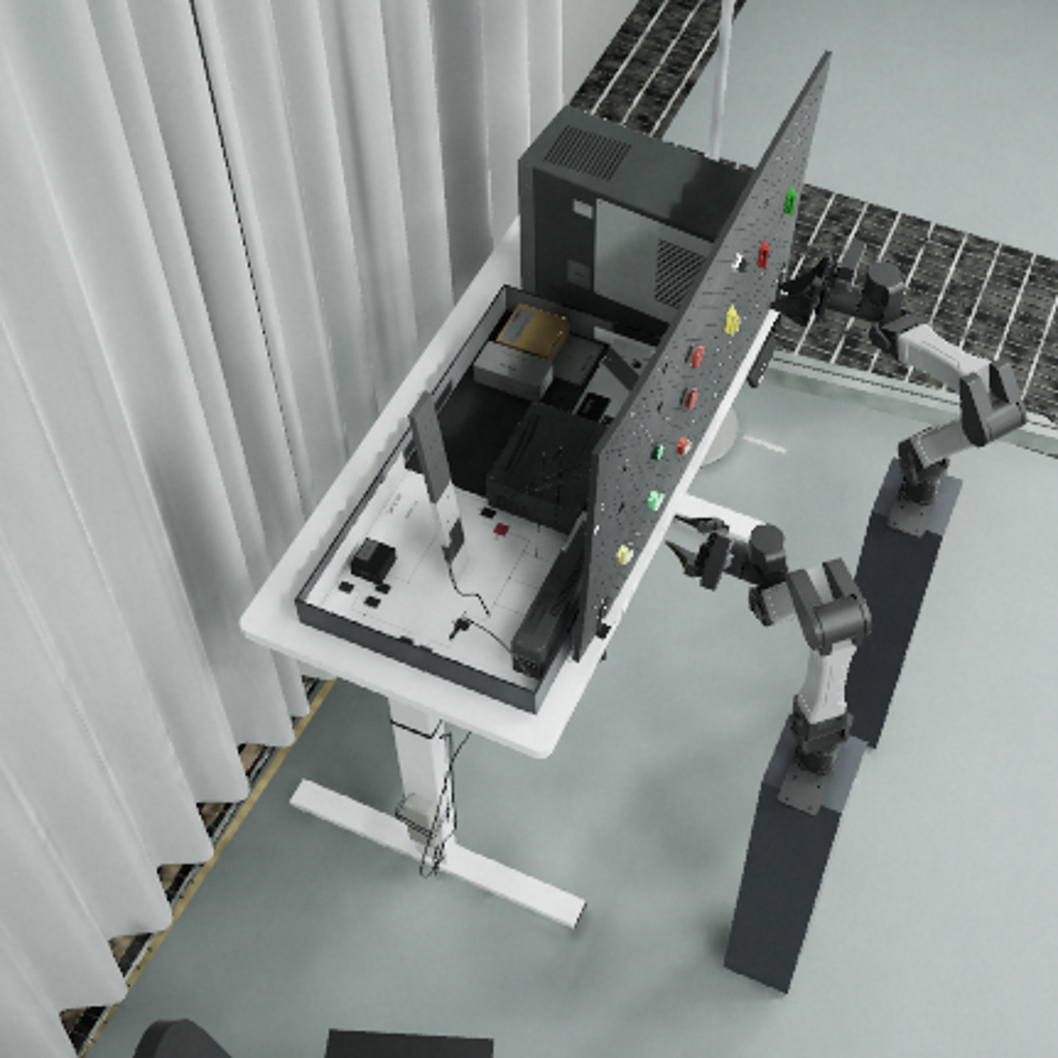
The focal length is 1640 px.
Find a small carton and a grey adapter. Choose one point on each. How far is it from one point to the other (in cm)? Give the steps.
Small carton: pixel (533, 330), depth ≈ 323.7 cm
Grey adapter: pixel (489, 371), depth ≈ 316.4 cm
Gap in the image plane ≈ 11.7 cm
Depth gap = 323.7 − 316.4 = 7.3 cm
Distance = √(gap in the image plane² + depth gap²) = √(11.7² + 7.3²) = 13.8 cm
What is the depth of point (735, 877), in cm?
348.3
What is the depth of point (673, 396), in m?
2.69
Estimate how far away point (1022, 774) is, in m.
3.65
